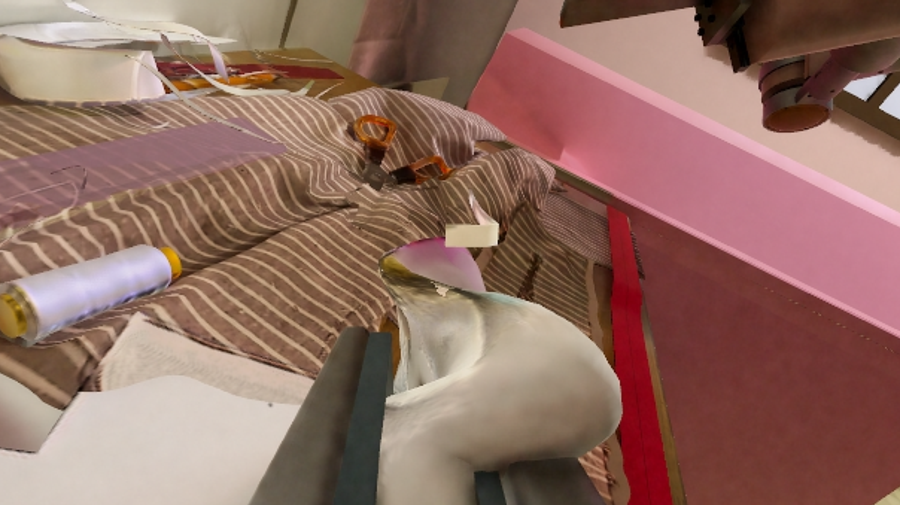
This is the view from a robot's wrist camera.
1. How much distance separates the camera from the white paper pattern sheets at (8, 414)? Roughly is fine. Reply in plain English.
The white paper pattern sheets at (8, 414) sits about 0.16 m away.
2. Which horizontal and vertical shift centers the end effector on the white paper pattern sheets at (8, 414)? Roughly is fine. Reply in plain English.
Go 0.12 m left and 0.04 m down.
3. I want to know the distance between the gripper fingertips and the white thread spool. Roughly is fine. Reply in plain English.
Looks like 0.16 m.
